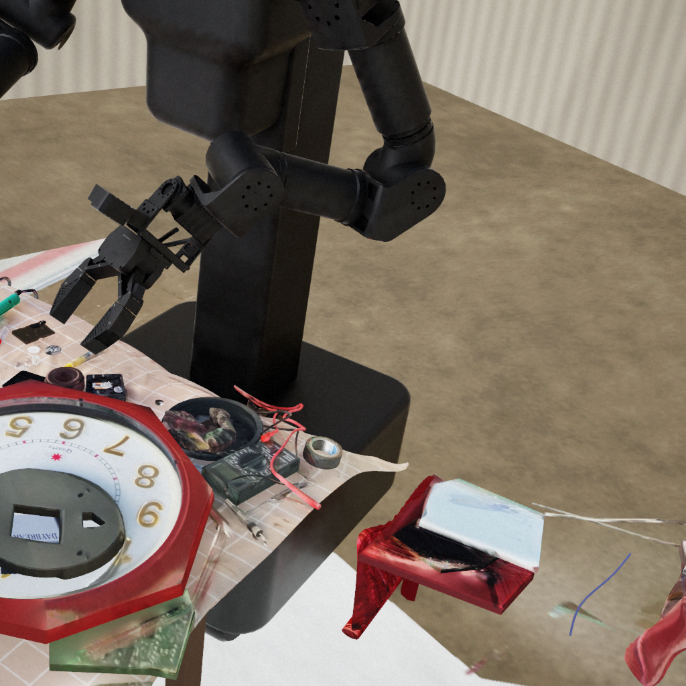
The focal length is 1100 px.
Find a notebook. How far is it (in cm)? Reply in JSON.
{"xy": [496, 520], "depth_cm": 190.5}
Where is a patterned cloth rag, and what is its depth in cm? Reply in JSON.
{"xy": [187, 437], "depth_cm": 157.3}
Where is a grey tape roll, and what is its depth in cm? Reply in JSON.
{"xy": [311, 447], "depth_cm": 161.5}
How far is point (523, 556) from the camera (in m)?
1.83
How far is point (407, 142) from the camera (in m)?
1.57
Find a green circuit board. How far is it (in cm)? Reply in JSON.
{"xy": [169, 630], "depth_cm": 126.7}
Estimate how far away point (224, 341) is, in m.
2.03
